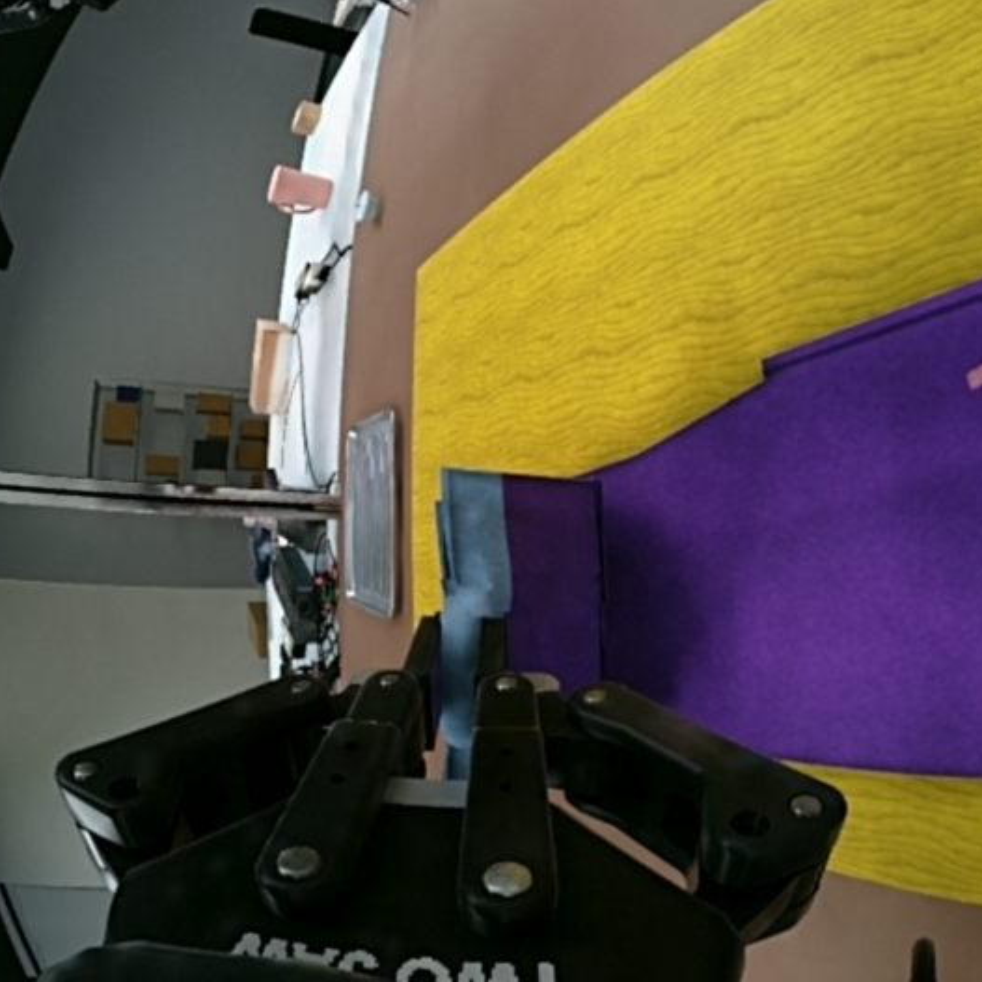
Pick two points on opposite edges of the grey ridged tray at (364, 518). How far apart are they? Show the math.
True size ≈ 26.1 cm
Edges: (369, 612), (372, 415)
Size in pixels = √((372 - 369)² + (612 - 415)²) = 197 px
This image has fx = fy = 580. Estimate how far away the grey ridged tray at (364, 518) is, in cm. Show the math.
Depth = focal length · true size / size in pixels = 580 · 26.1 / 197 = 76.8 cm
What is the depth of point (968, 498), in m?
0.127
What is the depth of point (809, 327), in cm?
18.5
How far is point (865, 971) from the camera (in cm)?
16.8
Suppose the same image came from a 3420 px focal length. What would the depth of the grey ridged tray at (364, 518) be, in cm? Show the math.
Depth = focal length · true size / size in pixels = 3420 · 26.1 / 197 = 453.1 cm
